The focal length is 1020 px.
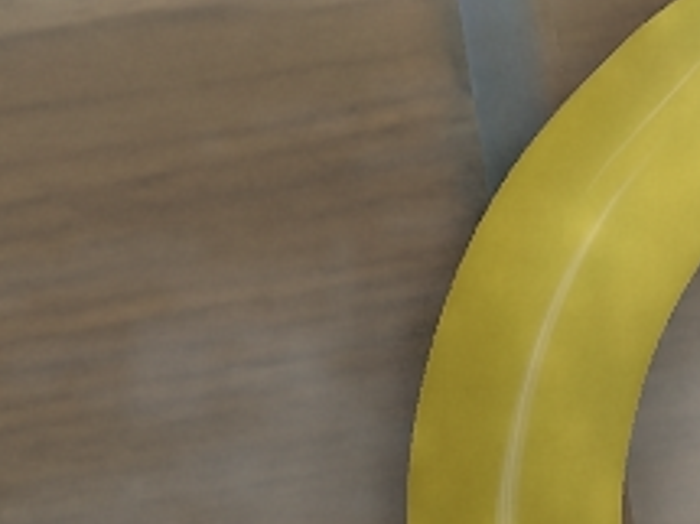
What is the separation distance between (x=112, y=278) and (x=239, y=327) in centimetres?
2.8

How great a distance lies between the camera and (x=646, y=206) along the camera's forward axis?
16.1cm

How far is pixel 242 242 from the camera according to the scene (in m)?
0.21

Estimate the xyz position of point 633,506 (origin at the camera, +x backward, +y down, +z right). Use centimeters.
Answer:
(-18.6, 4.7, 5.4)

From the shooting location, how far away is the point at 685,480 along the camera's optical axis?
0.18 metres

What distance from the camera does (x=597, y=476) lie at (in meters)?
0.16

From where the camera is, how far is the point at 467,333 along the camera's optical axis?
0.17 metres

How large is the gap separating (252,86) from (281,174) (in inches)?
0.73

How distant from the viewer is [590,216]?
6.32 inches

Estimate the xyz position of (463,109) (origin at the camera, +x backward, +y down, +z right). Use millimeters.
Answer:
(-202, -30, 23)

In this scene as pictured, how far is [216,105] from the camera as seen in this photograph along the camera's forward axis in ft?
0.69

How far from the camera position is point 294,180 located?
0.677 feet

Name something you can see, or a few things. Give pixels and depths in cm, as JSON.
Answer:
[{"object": "yellow banana", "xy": [529, 437], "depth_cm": 15.8}]
